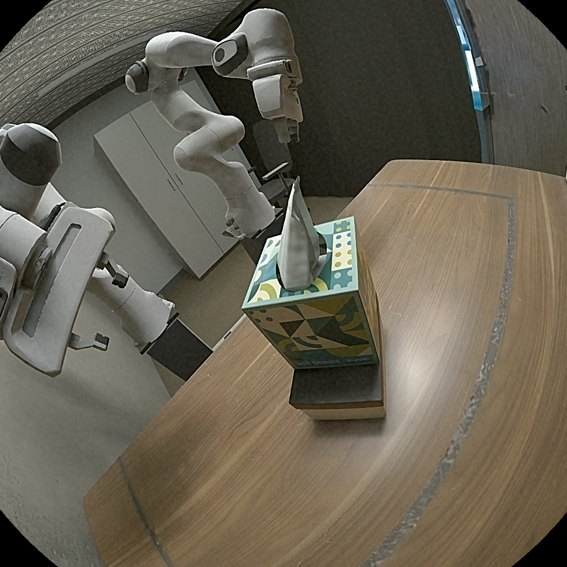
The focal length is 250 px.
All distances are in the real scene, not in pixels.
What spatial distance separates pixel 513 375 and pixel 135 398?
5.172 ft

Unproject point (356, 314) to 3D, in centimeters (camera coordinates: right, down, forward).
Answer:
(6.3, 2.7, 21.1)

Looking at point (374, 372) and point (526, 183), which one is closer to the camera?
point (374, 372)

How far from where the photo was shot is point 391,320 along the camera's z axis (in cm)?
39.1

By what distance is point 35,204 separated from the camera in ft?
0.668

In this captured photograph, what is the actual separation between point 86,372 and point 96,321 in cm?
83.2

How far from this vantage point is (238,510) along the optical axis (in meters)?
0.258

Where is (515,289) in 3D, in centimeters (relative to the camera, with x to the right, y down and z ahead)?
(39.5, 1.1, 30.0)

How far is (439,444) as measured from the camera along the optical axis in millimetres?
226

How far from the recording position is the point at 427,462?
0.218 meters

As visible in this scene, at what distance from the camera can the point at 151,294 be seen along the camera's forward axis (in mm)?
667

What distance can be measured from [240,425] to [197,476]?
12.6cm

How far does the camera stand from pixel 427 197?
57.2 cm

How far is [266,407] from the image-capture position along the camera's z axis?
1.234 ft

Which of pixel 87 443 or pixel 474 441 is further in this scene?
pixel 87 443

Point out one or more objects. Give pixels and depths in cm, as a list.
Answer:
- patterned tissue box (331,335): 24.0 cm

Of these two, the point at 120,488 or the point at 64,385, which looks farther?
the point at 64,385

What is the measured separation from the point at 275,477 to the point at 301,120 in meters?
0.659
